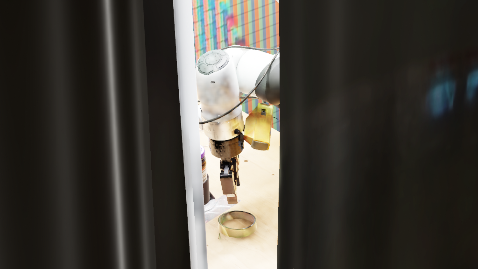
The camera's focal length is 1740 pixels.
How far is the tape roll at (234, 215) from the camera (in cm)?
380.1
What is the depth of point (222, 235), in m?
3.800
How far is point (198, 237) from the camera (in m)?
2.845
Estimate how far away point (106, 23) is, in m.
2.694
